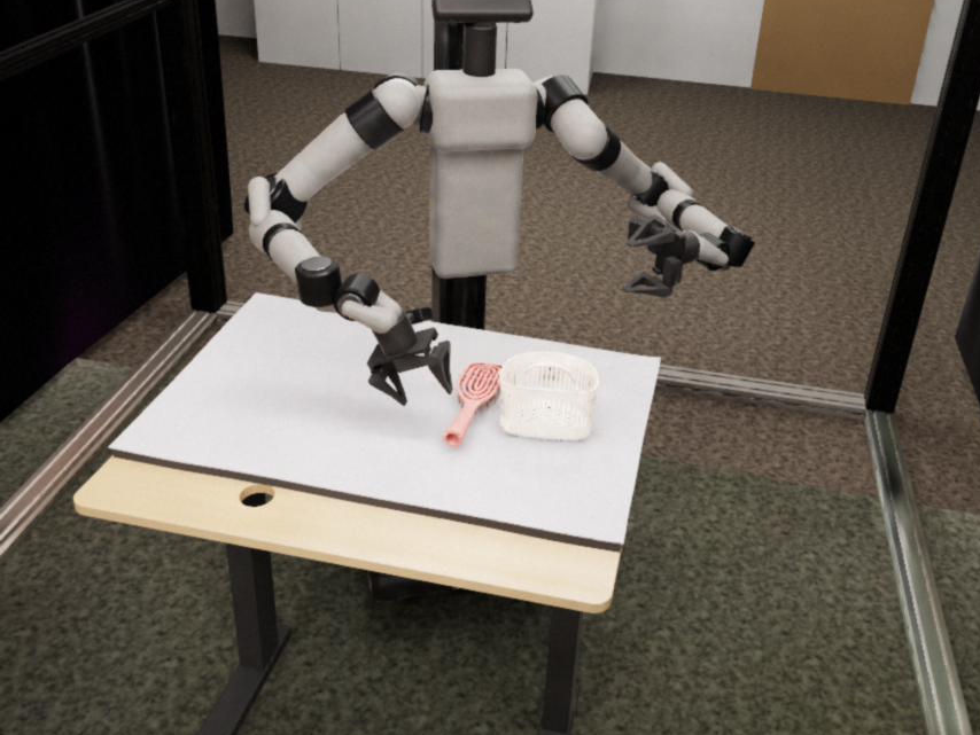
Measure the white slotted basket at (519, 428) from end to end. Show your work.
True size: about 15.3 cm
Opposite edges: (500, 391), (595, 399)
Size in the image = sqrt((595 - 500)^2 + (399 - 391)^2) = 95 px
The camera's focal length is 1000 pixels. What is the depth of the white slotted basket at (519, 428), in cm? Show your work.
Distance = focal length * true size / size in the image = 1000 * 15.3 / 95 = 161.1 cm
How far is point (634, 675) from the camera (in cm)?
206.5
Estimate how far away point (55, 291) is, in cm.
269.8
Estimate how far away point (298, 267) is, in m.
1.485
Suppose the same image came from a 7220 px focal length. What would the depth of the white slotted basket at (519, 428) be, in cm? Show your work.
Distance = focal length * true size / size in the image = 7220 * 15.3 / 95 = 1162.8 cm
